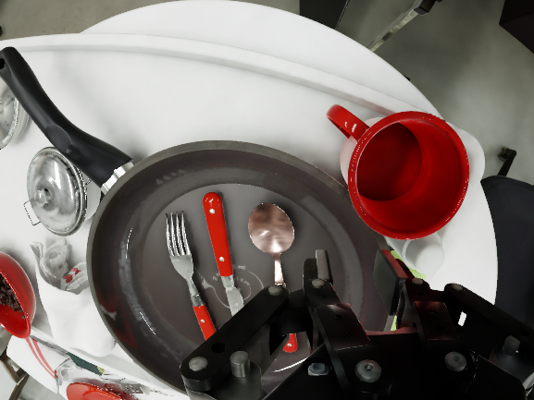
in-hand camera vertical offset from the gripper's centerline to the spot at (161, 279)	7.7 cm down
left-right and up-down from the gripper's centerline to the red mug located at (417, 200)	7.4 cm right; 2.2 cm up
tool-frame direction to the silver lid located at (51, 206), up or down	up
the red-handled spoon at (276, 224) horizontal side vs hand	left
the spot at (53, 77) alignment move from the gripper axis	30.6 cm left; 17.1 cm up
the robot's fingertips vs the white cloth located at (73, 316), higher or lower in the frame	higher
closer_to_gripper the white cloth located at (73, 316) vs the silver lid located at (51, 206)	the silver lid
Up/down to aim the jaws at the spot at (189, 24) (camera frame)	up
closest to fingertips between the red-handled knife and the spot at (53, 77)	the red-handled knife
